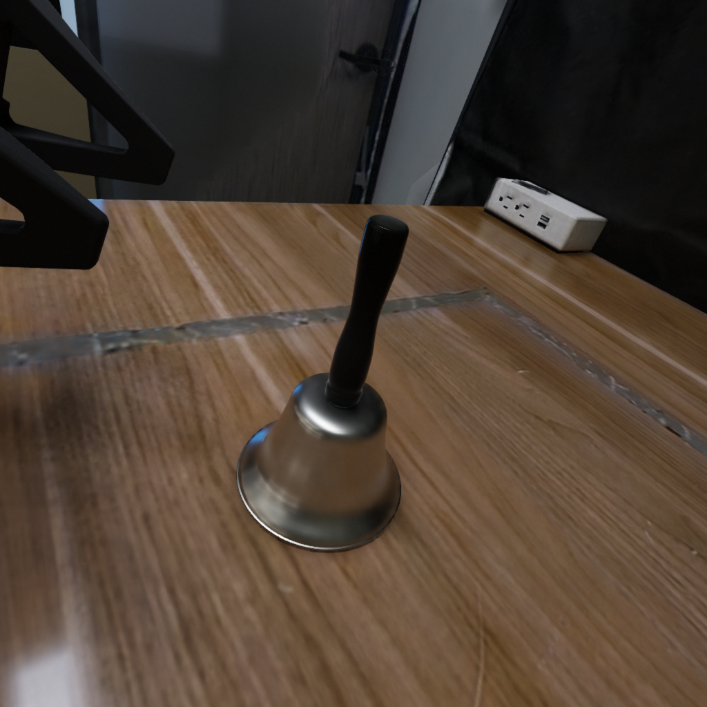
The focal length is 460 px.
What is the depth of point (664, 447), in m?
0.30
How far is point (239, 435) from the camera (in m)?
0.23
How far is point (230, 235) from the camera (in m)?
0.41
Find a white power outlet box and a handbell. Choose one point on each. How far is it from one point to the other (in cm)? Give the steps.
White power outlet box: pixel (532, 201), depth ≈ 59.2 cm
Handbell: pixel (333, 445), depth ≈ 17.7 cm
Gap in the image plane ≈ 33.1 cm
Depth gap = 59.2 − 17.7 = 41.5 cm
Total distance = √(gap in the image plane² + depth gap²) = √(33.1² + 41.5²) = 53.1 cm
